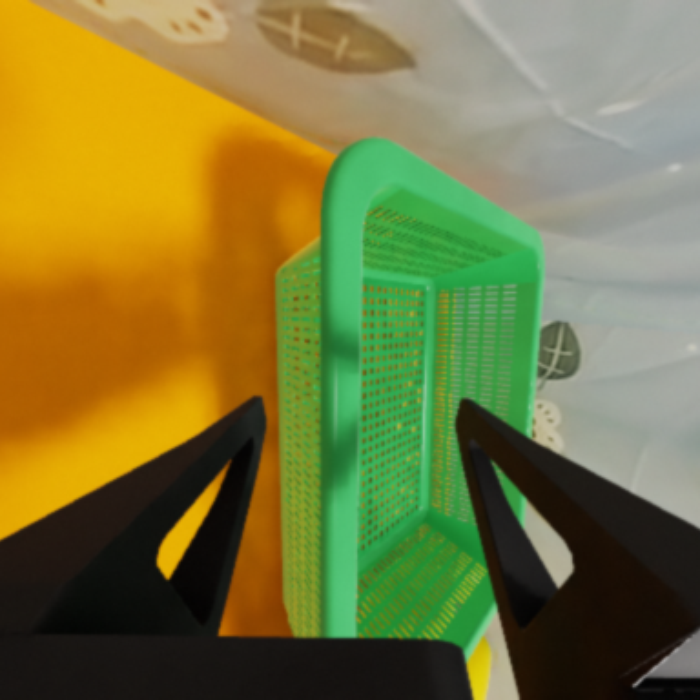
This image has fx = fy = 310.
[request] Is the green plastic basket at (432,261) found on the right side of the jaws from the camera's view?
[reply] yes
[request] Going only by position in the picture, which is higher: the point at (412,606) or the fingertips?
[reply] the fingertips
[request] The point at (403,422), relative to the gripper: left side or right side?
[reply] right
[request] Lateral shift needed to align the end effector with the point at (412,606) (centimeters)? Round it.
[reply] 5cm right
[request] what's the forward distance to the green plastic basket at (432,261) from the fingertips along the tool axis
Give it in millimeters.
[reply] ~177mm
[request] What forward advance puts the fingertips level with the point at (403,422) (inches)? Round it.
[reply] ~6in
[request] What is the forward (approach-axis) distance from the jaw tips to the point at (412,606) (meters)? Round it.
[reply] ~0.02m
